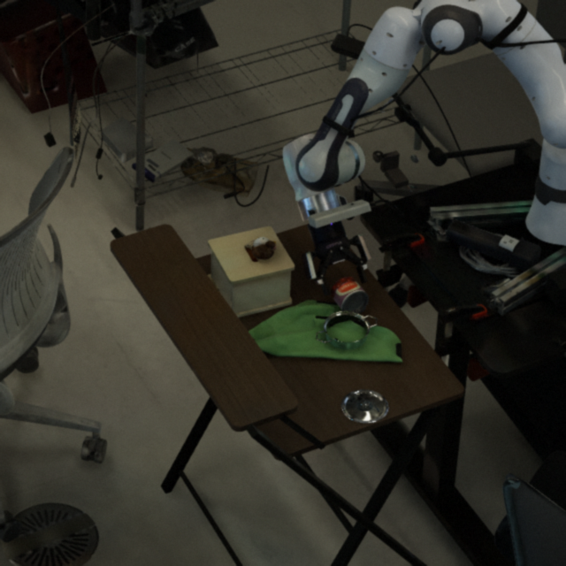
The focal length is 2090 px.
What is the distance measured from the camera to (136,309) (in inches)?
221.06

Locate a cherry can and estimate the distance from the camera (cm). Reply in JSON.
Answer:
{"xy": [345, 290], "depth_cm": 453.4}

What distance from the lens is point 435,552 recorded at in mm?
4997

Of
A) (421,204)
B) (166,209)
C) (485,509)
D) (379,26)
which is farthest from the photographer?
(166,209)

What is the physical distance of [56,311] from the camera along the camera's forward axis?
16.189 ft

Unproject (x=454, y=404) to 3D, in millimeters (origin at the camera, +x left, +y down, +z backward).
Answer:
(-395, 281, -4825)

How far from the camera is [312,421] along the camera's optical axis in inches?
169.96

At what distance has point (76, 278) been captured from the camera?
5701mm

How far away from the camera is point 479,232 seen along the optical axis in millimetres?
4611

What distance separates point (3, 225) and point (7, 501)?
105.9 centimetres

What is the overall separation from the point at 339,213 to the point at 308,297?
0.761ft

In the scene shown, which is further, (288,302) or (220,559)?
(220,559)

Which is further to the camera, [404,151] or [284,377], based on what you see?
[404,151]

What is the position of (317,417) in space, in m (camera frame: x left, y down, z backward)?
(-0.071, 0.279, -4.325)

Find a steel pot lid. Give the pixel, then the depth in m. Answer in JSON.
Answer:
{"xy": [370, 412], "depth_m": 4.337}

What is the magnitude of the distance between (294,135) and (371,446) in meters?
1.308

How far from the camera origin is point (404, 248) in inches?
183.91

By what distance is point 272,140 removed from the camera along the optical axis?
621.4 centimetres

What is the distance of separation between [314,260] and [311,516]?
71.9 cm
